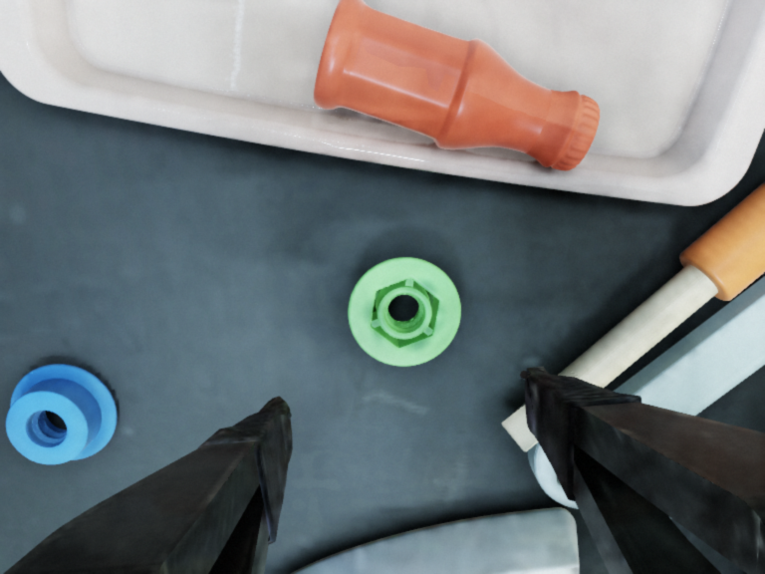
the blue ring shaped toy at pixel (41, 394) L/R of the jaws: left
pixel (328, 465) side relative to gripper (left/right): left
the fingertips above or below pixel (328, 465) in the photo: above
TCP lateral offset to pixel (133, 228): 3 inches to the left
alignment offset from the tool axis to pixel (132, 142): 3 inches to the left, 2 inches up
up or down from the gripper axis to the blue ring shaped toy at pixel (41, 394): down
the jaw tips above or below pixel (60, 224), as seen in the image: below
